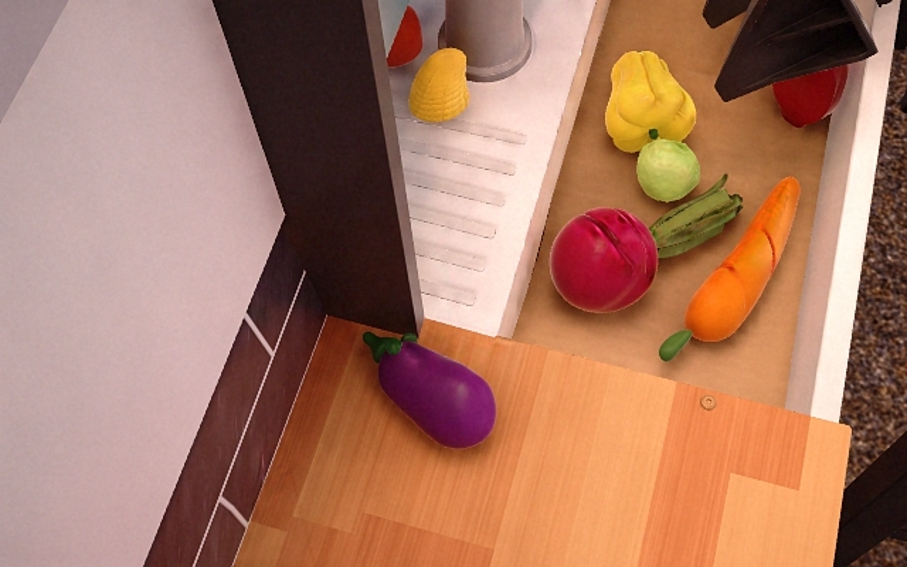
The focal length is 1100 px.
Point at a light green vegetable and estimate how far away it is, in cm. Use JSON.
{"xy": [675, 170], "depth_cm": 61.1}
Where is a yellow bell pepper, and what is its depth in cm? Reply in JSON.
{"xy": [651, 115], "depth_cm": 61.7}
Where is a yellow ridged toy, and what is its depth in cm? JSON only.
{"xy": [441, 71], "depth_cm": 54.3}
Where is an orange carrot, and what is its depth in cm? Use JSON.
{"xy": [758, 257], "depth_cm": 58.1}
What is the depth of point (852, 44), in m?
0.53
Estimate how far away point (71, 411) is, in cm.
29.5
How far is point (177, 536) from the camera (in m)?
0.40
